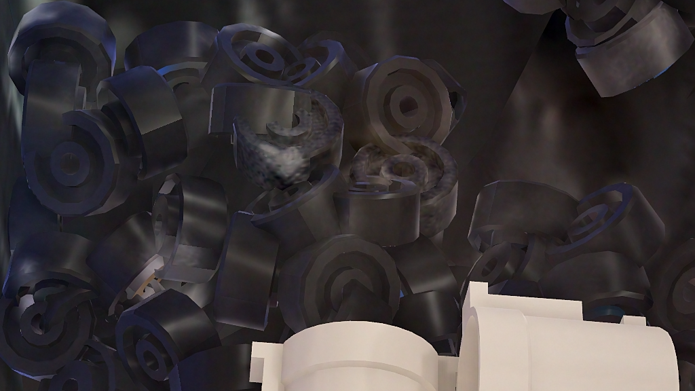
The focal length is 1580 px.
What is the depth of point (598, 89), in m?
0.411
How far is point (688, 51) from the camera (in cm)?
42.9
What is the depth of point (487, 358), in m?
0.326
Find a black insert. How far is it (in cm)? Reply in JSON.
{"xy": [439, 176], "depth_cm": 41.2}
